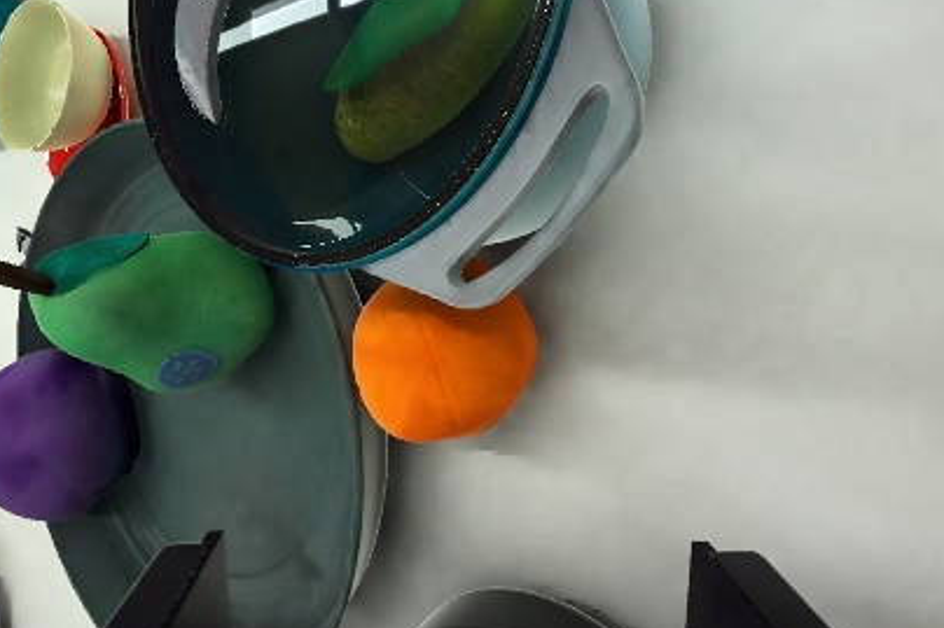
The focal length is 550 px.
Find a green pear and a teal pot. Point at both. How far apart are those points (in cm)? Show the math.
Green pear: at (146, 306), depth: about 18.0 cm
Teal pot: at (578, 68), depth: about 8.2 cm
Offset across the image: about 12.4 cm
Depth offset = 18.0 - 8.2 = 9.8 cm
Straight-line distance = sqrt(offset across the image^2 + depth offset^2) = sqrt(12.4^2 + 9.8^2) = 15.8 cm
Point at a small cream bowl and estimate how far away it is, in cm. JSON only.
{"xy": [33, 59], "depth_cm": 30.8}
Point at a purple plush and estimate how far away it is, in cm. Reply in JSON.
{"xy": [38, 414], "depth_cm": 25.5}
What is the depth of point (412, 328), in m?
0.145
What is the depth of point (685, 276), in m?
0.149
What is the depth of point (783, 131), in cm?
13.5
